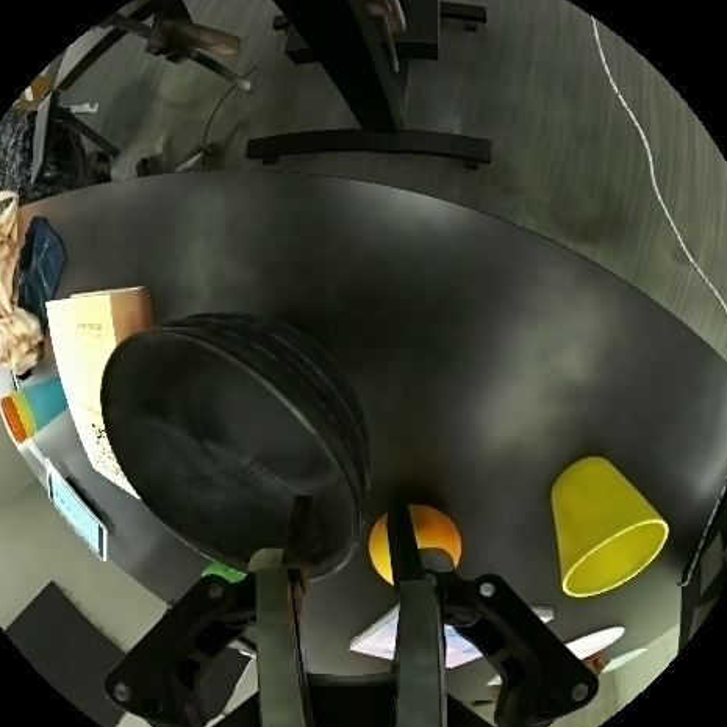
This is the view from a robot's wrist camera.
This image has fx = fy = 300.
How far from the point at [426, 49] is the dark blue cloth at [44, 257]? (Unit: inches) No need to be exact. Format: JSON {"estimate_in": 38}
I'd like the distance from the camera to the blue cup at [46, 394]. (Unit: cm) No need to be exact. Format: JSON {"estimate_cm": 26}
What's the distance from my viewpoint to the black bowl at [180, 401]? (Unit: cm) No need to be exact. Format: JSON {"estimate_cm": 18}
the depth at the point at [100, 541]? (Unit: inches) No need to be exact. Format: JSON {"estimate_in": 17}
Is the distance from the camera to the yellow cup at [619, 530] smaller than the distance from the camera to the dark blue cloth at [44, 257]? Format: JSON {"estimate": true}
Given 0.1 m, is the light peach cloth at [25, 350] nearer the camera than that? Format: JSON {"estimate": false}
